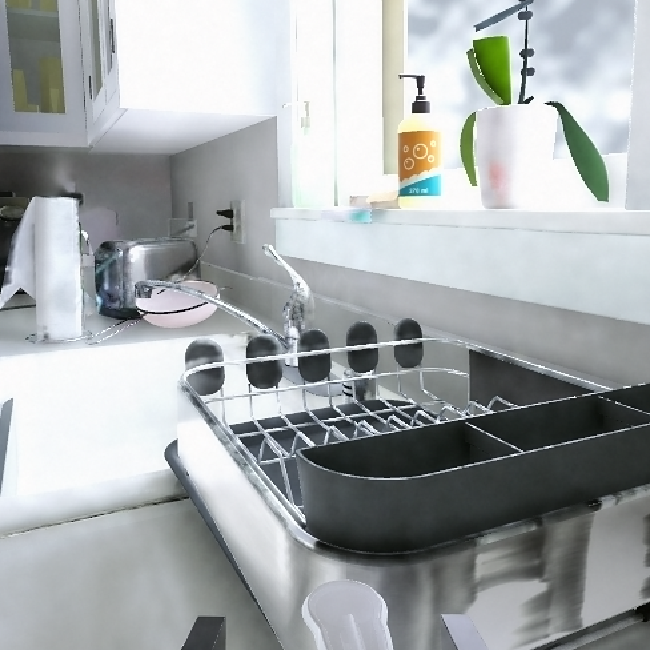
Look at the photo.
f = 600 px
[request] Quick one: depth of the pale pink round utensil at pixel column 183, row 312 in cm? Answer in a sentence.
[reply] By my estimate, the pale pink round utensil at pixel column 183, row 312 is 130.4 centimeters from the camera.
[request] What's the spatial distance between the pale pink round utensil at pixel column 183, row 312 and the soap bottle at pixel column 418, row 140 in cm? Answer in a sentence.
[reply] As the crow flies, the pale pink round utensil at pixel column 183, row 312 to the soap bottle at pixel column 418, row 140 is 70.9 centimeters.
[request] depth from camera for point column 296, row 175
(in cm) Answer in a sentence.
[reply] Along the camera's viewing axis, point column 296, row 175 is 109.0 centimeters out.
